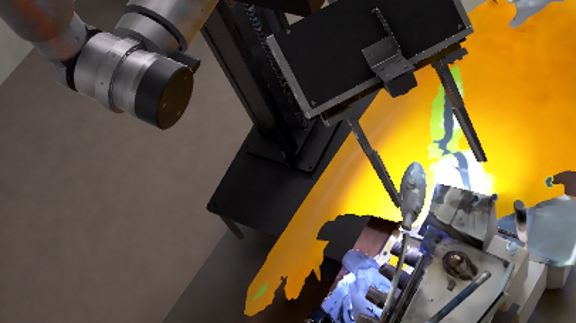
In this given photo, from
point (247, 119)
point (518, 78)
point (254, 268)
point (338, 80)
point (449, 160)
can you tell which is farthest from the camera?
point (247, 119)

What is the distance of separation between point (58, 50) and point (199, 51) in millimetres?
1653

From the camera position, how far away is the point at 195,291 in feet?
6.347

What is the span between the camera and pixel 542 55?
1.137 m

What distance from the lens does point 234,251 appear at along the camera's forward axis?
196.2 centimetres

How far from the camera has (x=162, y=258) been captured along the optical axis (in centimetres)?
201.3

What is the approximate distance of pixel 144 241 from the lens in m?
2.058

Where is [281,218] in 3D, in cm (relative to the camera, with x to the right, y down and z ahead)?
(-1.4, 12.8, 158.7)

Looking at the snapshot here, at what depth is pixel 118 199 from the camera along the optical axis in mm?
2158

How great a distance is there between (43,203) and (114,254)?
334 mm

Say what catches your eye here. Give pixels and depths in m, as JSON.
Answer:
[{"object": "sewing machine cloth plate", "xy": [548, 244], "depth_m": 0.918}, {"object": "grey gooseneck lamp", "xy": [409, 187], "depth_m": 0.813}]

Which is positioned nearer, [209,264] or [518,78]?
[518,78]

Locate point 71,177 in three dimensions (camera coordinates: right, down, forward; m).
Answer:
(-0.676, 0.051, 2.247)

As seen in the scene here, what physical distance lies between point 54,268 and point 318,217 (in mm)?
1232

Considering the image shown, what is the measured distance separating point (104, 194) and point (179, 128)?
1.002 feet

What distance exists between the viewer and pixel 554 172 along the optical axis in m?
0.977

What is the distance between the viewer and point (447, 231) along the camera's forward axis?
838 mm

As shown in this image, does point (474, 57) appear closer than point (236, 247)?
Yes
